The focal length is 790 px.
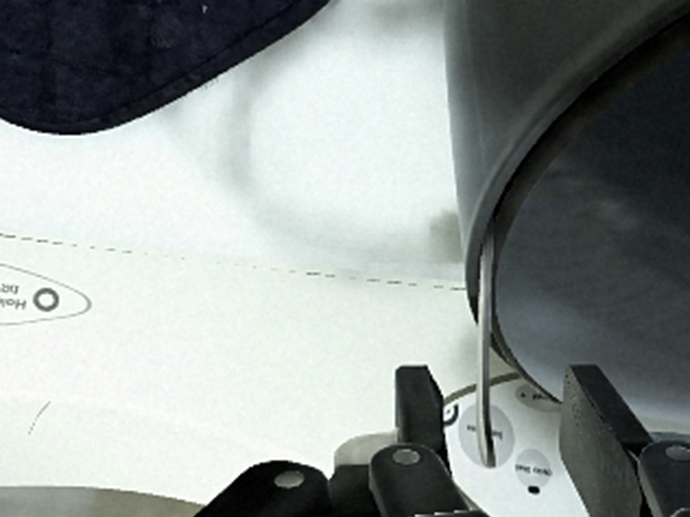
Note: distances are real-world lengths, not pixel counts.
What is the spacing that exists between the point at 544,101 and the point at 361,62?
0.145 metres

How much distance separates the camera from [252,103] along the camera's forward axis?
317 millimetres

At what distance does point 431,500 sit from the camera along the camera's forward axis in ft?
0.359

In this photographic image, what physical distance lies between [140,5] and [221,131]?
0.225 ft

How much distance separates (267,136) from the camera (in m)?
0.330

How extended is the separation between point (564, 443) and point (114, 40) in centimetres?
20.3

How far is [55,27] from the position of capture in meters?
0.276

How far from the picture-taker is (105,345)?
1.212 ft

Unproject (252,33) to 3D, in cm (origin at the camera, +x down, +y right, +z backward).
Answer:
(-7.6, -3.1, -28.2)

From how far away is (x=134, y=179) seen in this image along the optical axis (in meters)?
0.351

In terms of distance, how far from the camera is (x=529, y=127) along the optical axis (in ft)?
0.554

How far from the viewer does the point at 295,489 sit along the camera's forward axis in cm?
11.4

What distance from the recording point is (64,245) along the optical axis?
1.240 feet

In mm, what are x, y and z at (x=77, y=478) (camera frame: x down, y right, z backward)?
(121, -145, -428)

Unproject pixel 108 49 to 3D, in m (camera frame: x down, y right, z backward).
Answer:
(-0.071, -0.081, -0.283)

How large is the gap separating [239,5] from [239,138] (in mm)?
71

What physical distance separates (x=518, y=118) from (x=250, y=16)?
0.130 metres
